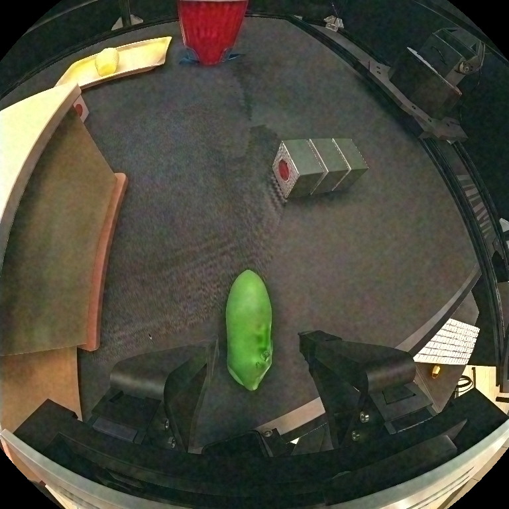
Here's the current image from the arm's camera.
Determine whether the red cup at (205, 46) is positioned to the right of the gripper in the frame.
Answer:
no
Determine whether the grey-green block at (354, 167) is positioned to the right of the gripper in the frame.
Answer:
yes
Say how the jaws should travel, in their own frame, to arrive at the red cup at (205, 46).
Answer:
0.068 m left / 0.318 m up / 0.102 m forward
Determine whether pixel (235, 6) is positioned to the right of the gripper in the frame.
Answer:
no
